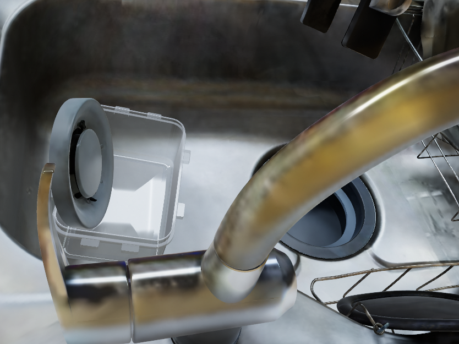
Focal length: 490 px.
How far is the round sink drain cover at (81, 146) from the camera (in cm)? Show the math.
Actual span ≈ 13.5 cm
Edge pixels: (81, 98), (81, 228)
Span in pixels = 228 − 98 = 130 px
Depth = focal length × actual span ÷ span in pixels = 490 × 13.5 ÷ 130 = 50.9 cm
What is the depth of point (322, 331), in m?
0.380
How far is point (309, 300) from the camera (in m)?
0.396
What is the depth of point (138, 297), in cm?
26.4
